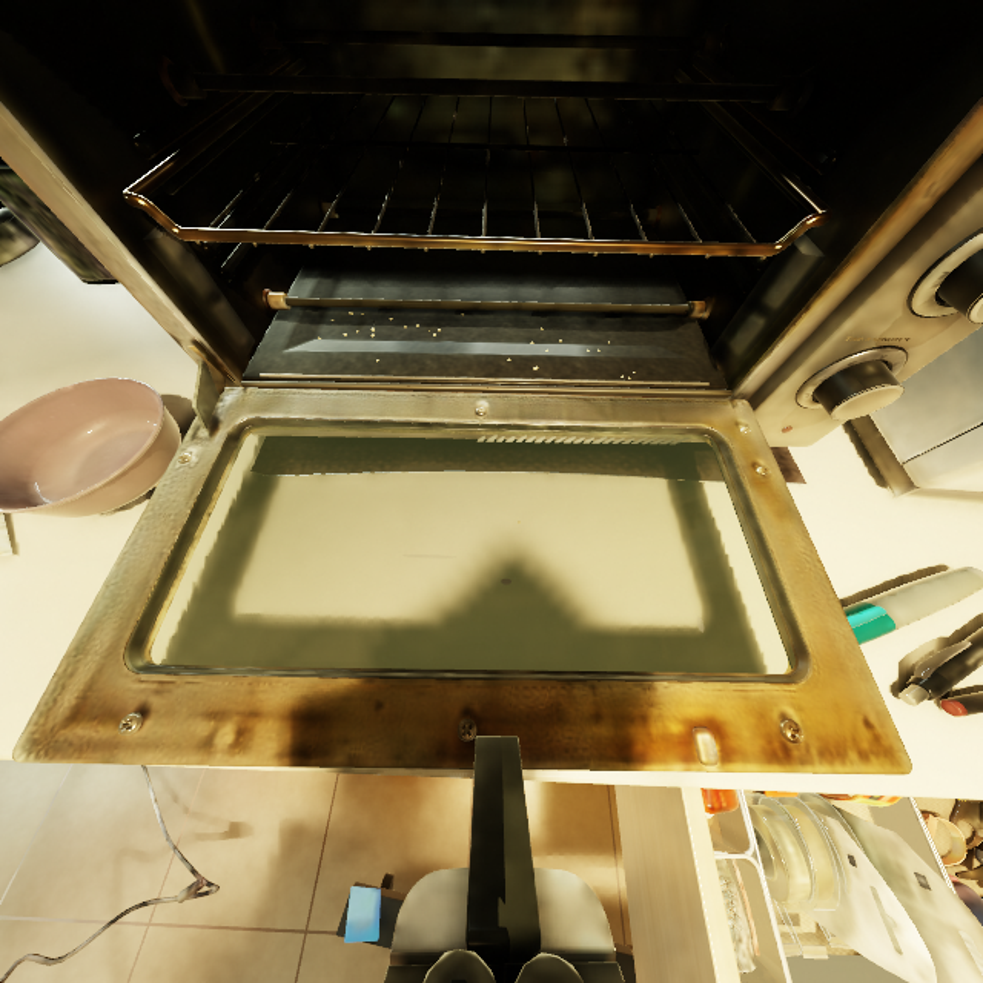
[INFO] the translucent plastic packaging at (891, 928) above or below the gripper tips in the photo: below
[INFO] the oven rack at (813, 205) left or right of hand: right
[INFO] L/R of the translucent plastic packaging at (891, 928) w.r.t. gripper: right
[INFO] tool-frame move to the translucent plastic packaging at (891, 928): 10.9 in to the right, 9.8 in down and 4.1 in forward
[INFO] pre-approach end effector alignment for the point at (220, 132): 6.1 in to the left and 10.3 in up
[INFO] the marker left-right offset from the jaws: 10.7 in to the right
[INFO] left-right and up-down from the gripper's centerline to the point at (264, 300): 6.4 in to the left and 7.4 in up
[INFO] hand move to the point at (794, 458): 10.0 in to the right, 2.9 in up and 7.9 in forward
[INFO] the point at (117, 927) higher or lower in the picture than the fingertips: lower
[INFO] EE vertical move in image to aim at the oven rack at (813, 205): up
